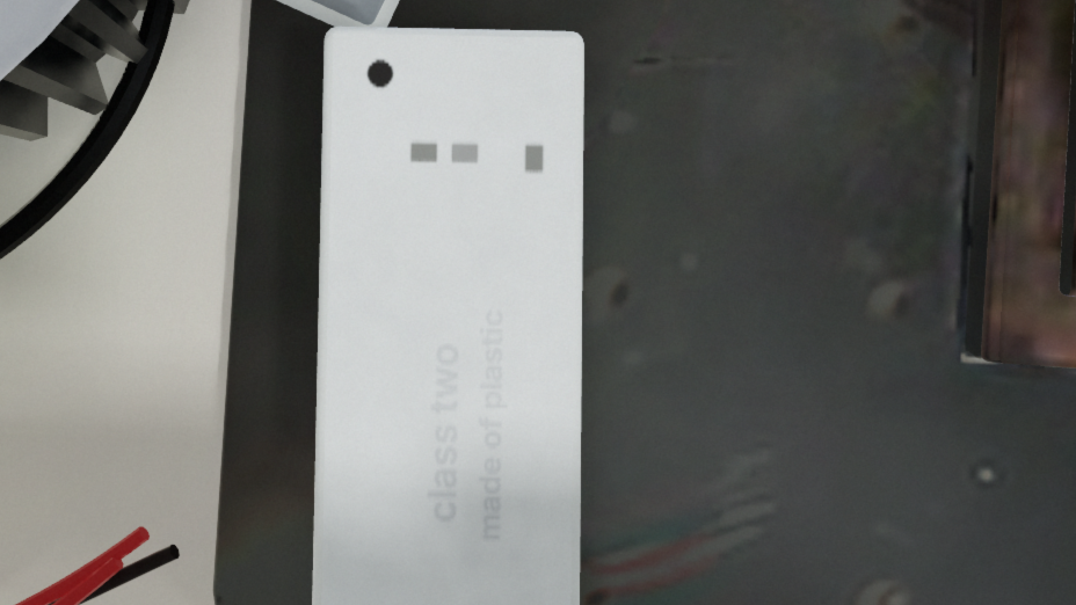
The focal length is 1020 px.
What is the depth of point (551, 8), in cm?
13.9
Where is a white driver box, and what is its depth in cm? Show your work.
Pixel: (463, 310)
Endpoints: (317, 363), (581, 365)
Apparent span = √((581 − 317)² + (365 − 363)²) = 264 px
True span ≈ 3.0 cm
Distance = focal length × true span / apparent span = 1020 × 3.0 / 264 = 11.6 cm
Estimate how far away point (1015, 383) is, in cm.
13.8
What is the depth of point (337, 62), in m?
0.115
